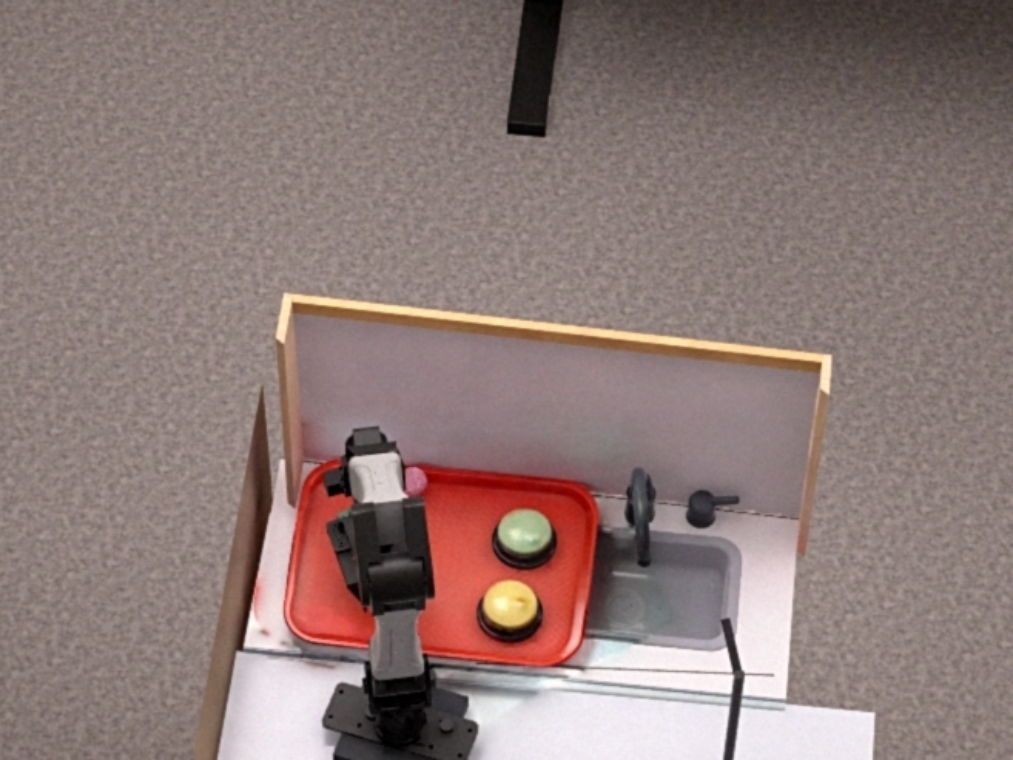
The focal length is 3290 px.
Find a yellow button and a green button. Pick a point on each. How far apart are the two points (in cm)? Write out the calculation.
Yellow button: at (515, 618), depth ≈ 440.3 cm
Green button: at (528, 538), depth ≈ 447.2 cm
Gap across the image ≈ 10.6 cm
Depth gap = 447.2 - 440.3 = 6.9 cm
Straight-line distance = √(gap across the image² + depth gap²) = √(10.6² + 6.9²) = 12.6 cm
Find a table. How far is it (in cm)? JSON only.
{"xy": [765, 663], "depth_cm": 442.0}
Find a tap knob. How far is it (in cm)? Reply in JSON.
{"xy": [697, 518], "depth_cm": 452.4}
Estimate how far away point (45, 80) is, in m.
5.939
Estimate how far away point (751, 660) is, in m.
4.422
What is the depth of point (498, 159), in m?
5.858
